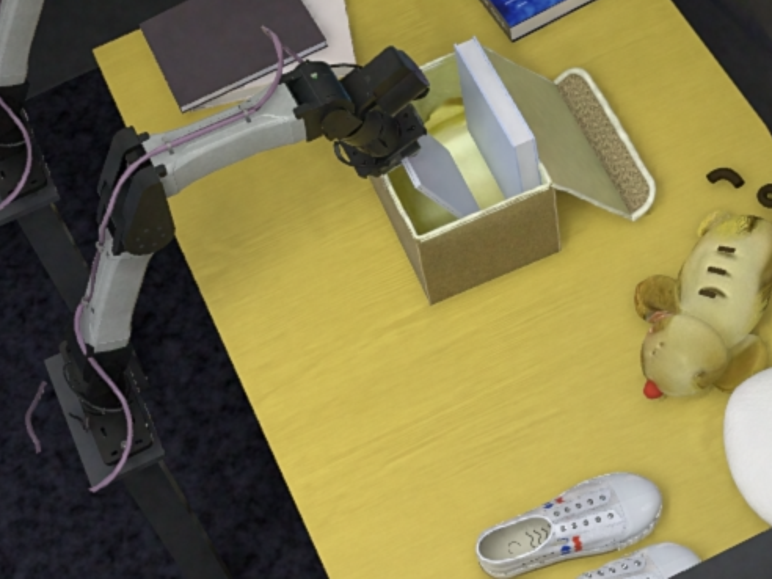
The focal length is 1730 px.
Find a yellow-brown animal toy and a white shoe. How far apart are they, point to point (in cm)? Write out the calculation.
Yellow-brown animal toy: at (717, 265), depth ≈ 220.4 cm
White shoe: at (595, 520), depth ≈ 206.3 cm
Offset across the image ≈ 34.5 cm
Depth offset = 220.4 − 206.3 = 14.1 cm
Total distance = √(offset across the image² + depth offset²) = √(34.5² + 14.1²) = 37.3 cm
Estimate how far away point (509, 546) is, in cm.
210.8
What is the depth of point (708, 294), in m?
2.183
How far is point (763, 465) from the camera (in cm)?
204.6
